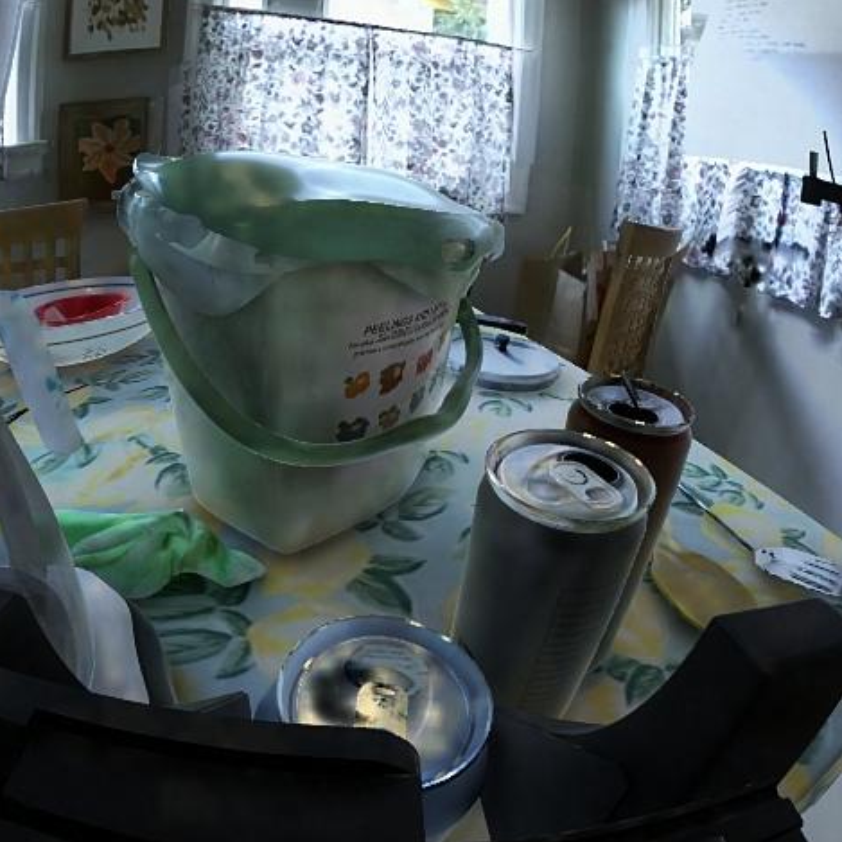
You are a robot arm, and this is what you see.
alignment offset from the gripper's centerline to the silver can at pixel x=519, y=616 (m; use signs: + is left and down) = (-0.050, -0.019)
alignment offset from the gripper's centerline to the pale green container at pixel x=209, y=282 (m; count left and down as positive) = (+0.068, -0.109)
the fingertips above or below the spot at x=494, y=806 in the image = above
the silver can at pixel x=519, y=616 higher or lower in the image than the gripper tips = higher
